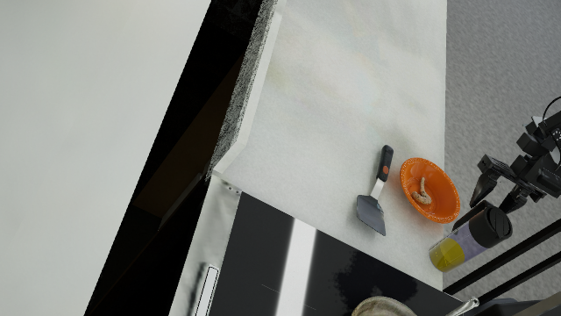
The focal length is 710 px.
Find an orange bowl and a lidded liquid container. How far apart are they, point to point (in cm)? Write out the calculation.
Orange bowl: at (441, 202), depth ≈ 162.7 cm
Lidded liquid container: at (440, 253), depth ≈ 149.4 cm
Difference across the image ≈ 10.4 cm
Depth difference = 162.7 - 149.4 = 13.3 cm
Total distance = √(difference across the image² + depth difference²) = √(10.4² + 13.3²) = 16.9 cm
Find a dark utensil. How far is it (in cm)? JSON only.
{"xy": [364, 211], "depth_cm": 147.0}
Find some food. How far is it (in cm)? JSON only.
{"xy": [428, 199], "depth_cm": 160.6}
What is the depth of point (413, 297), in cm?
143.2
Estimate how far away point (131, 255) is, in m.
2.087
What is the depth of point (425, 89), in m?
1.871
